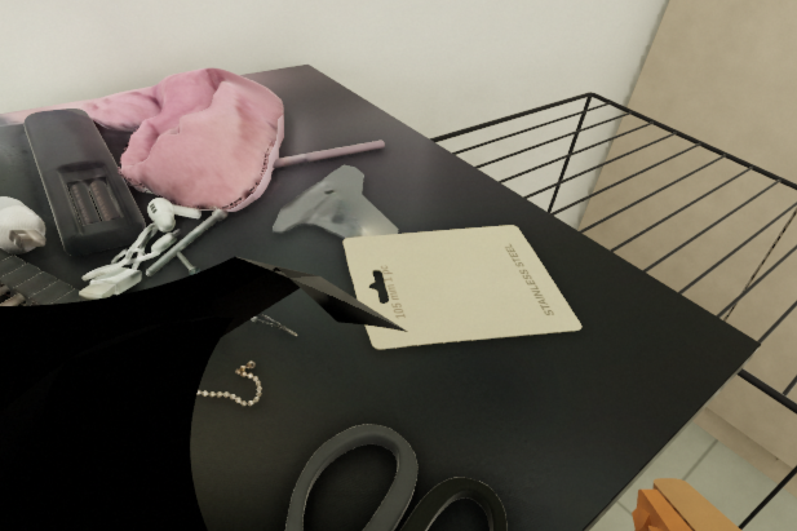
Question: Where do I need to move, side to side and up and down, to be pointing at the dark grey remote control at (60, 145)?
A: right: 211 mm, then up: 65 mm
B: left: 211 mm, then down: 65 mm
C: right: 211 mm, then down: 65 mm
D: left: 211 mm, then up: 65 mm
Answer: D

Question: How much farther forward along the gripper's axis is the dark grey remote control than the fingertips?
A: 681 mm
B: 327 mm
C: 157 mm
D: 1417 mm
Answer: B

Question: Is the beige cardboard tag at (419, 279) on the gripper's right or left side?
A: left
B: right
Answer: B

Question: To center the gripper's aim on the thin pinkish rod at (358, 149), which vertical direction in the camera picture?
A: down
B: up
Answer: B

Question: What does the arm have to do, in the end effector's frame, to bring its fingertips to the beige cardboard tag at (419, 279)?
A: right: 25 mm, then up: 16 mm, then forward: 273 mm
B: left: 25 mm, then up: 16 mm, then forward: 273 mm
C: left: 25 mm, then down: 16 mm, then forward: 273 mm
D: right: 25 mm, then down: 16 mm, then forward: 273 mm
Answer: D

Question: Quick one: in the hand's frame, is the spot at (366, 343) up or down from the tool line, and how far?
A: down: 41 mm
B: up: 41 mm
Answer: A

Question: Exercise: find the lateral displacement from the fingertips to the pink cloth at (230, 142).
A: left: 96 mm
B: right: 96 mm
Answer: A

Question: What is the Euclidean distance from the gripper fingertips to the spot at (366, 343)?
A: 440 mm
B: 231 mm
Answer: B

